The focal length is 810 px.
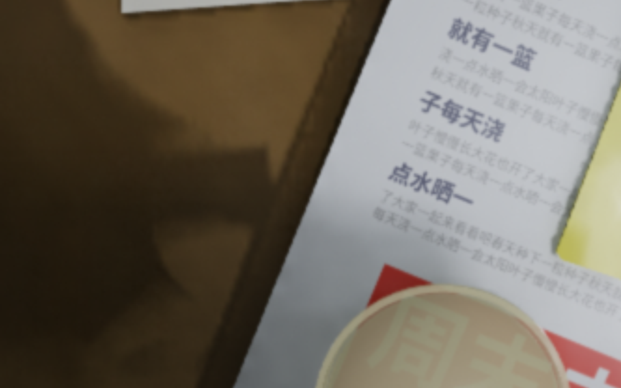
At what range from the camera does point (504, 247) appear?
17.8 centimetres

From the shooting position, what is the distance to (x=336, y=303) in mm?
187

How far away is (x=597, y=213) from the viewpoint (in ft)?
0.56

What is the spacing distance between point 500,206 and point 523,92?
0.03 metres

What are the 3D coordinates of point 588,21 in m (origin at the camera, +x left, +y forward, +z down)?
(-0.060, 0.168, -0.037)

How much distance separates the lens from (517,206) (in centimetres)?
17.6

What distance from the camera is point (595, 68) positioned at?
0.554 feet

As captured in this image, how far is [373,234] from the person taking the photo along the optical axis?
0.601 feet

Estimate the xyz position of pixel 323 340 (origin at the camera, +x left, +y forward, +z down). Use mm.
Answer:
(-3, 189, 33)

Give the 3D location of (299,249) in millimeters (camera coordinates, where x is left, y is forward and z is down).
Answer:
(2, 187, 12)

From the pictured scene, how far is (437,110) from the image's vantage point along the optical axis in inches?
6.94

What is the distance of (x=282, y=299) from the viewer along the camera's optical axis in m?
0.19

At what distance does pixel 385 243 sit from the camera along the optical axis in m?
0.18
